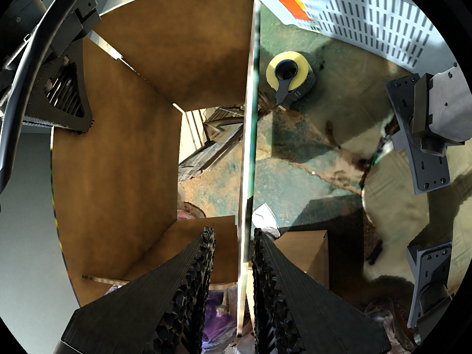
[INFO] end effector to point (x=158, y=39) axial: 0.110 meters.
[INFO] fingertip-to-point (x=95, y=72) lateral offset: Left by 0.129 meters.
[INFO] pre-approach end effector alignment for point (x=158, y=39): Left by 0.078 meters / up by 0.129 meters.
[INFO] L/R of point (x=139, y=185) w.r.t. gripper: Left.
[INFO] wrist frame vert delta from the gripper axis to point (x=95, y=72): Up by 0.101 meters.
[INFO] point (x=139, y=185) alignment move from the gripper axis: Left by 0.135 meters / down by 0.045 meters.
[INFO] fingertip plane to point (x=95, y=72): 0.074 meters.
